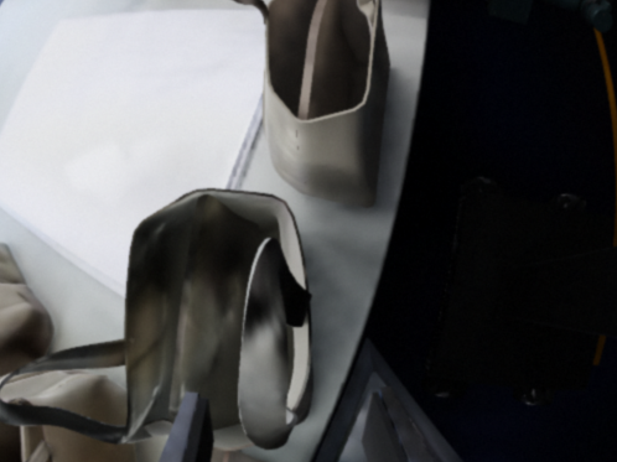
Prompt: In the wrist view, how should the gripper be shifted to sit in line with the spot at pixel 271,307?
Response: left: 5mm; up: 20mm

Prompt: Relative to where the hand is now, is the beige tote bag at 233,339 left or right?
Response: left

Prompt: How far left or right of the fingertips is the spot at pixel 136,404?
Response: left: 120mm

Prompt: How far ahead along the tool axis is the beige tote bag at 233,339 from the TCP?
Response: 267mm

